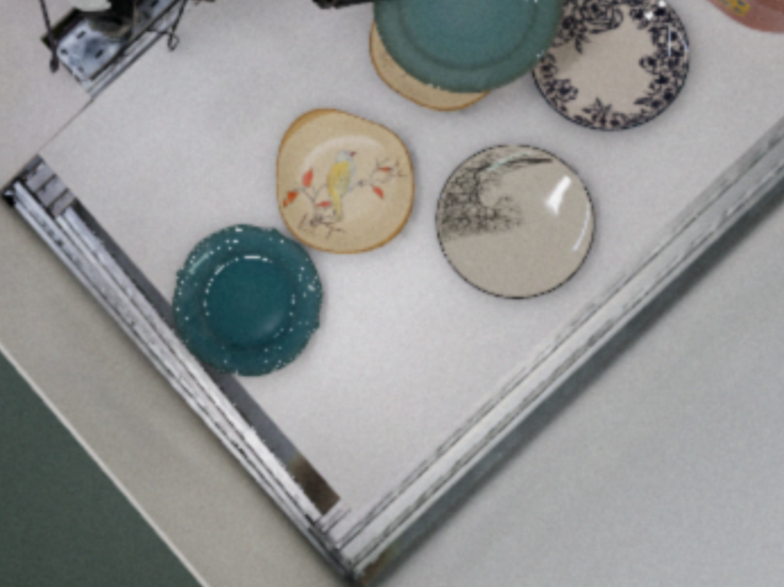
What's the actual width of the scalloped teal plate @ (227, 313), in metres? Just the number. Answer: 0.21
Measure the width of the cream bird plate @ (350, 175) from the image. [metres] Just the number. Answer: 0.20
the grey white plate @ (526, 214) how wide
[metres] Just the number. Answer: 0.22
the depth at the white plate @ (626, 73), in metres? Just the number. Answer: 1.60
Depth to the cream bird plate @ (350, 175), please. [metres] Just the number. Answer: 1.62
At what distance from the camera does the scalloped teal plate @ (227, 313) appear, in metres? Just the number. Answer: 1.62
